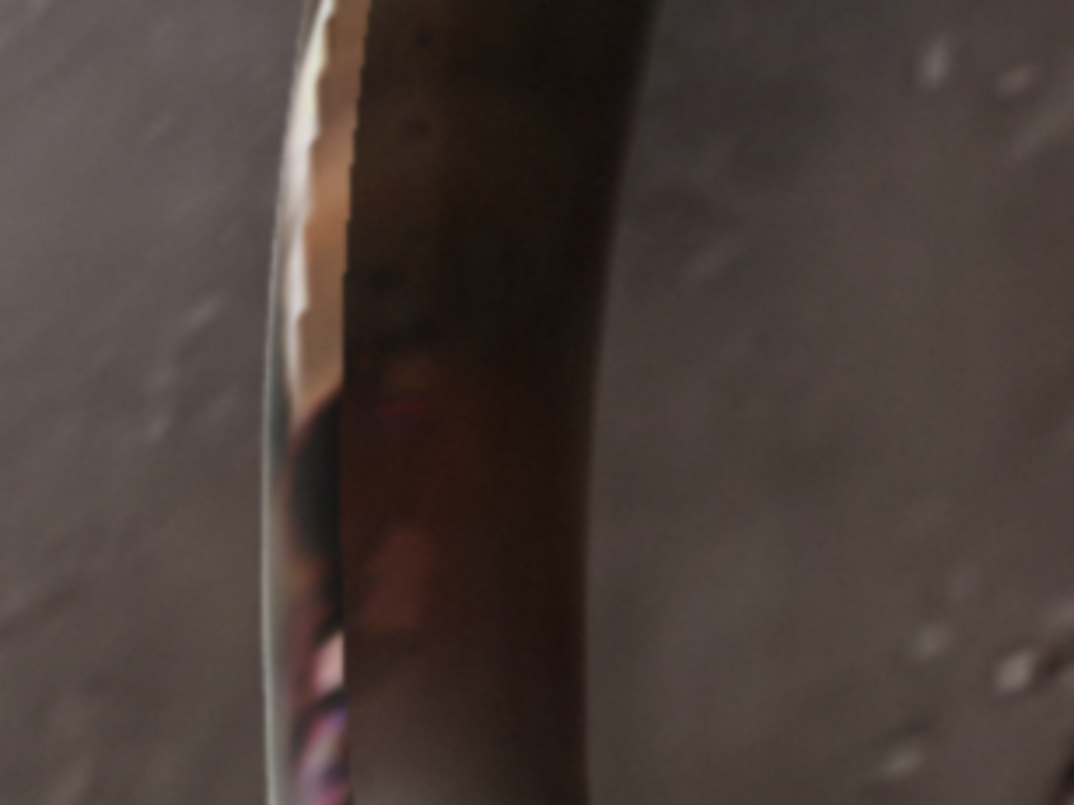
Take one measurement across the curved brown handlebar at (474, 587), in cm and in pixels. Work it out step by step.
Actual span ~ 2.2 cm
Edge pixels: (262, 582), (590, 590)
Span in pixels = sqrt((590 - 262)**2 + (590 - 582)**2) = 328 px
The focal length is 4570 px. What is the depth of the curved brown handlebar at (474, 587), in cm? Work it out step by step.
Distance = focal length * actual span / span in pixels = 4570 * 2.2 / 328 = 30.7 cm
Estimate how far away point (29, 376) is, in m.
0.435
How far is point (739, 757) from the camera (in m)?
0.337
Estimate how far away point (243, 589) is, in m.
0.388
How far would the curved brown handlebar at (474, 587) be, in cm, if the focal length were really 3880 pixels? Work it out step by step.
Distance = focal length * actual span / span in pixels = 3880 * 2.2 / 328 = 26.0 cm
